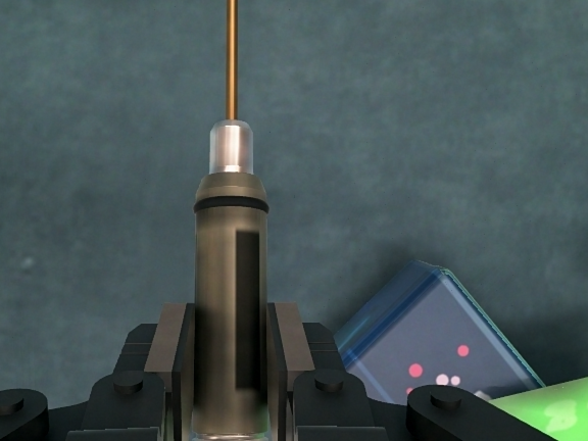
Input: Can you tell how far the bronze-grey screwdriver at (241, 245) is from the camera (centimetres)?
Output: 15.4 cm
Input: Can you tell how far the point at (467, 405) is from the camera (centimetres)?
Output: 11.0 cm
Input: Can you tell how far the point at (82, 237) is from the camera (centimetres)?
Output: 25.5 cm
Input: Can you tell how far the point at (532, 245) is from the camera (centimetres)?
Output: 27.1 cm
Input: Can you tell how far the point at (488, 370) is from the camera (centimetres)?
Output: 23.1 cm
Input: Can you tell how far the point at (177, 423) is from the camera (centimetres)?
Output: 12.3 cm
